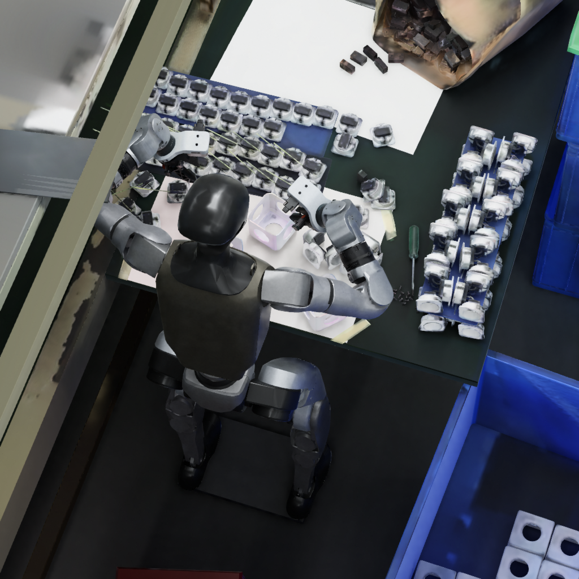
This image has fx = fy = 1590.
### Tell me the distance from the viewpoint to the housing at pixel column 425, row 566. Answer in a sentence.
Looking through the camera, the housing at pixel column 425, row 566 is about 3.33 m away.

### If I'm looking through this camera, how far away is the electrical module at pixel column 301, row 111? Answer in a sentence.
In camera coordinates, the electrical module at pixel column 301, row 111 has a depth of 3.43 m.

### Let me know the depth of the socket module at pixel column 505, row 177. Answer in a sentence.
The estimated depth of the socket module at pixel column 505, row 177 from the camera is 3.27 m.

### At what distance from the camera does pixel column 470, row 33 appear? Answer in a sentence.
Pixel column 470, row 33 has a depth from the camera of 3.34 m.

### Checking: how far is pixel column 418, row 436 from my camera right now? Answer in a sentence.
Along the camera's viewing axis, pixel column 418, row 436 is 3.92 m out.

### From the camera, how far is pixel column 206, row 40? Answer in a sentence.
The camera's distance to pixel column 206, row 40 comes out to 3.56 m.

